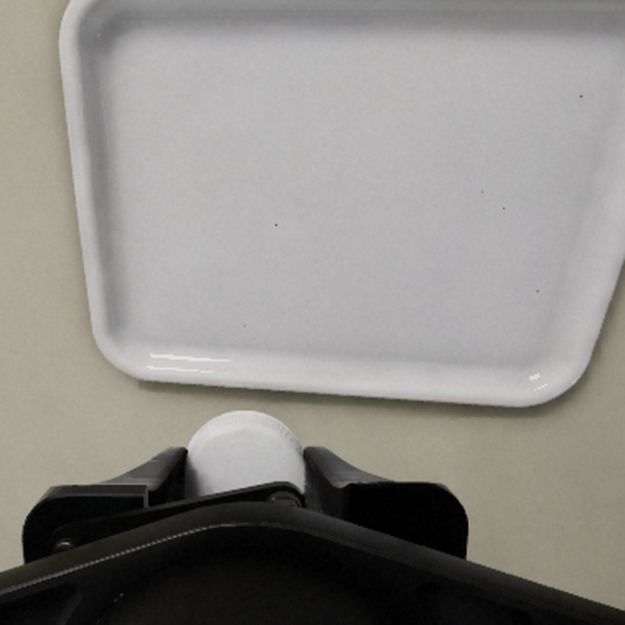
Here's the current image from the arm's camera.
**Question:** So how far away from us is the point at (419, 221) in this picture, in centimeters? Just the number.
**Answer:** 28.0

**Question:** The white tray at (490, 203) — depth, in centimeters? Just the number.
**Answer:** 27.8

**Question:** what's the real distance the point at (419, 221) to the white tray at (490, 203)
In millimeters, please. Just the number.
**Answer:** 33

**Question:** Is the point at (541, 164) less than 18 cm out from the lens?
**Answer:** No

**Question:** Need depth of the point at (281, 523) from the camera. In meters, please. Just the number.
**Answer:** 0.083

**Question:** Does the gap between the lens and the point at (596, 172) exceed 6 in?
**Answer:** Yes

